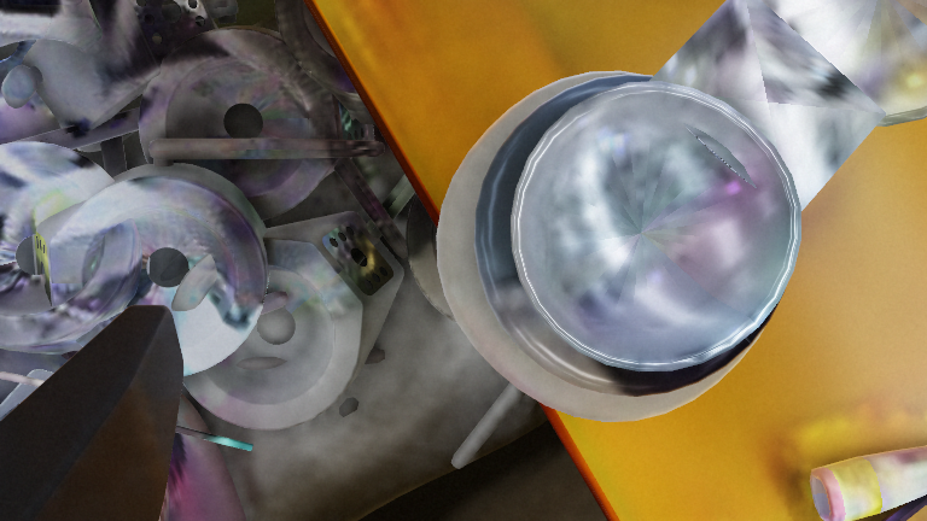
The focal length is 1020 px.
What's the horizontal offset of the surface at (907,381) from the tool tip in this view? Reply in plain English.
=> That's 10.9 cm to the right.
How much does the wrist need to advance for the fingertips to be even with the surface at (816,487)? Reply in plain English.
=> Close to 8.6 cm.
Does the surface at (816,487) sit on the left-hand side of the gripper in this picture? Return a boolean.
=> false
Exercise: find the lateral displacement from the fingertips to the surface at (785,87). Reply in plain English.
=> I'd say 4.0 cm to the right.
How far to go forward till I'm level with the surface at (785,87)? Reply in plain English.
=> 6.0 cm or so.
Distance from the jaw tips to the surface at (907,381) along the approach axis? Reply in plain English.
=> 11.0 cm.
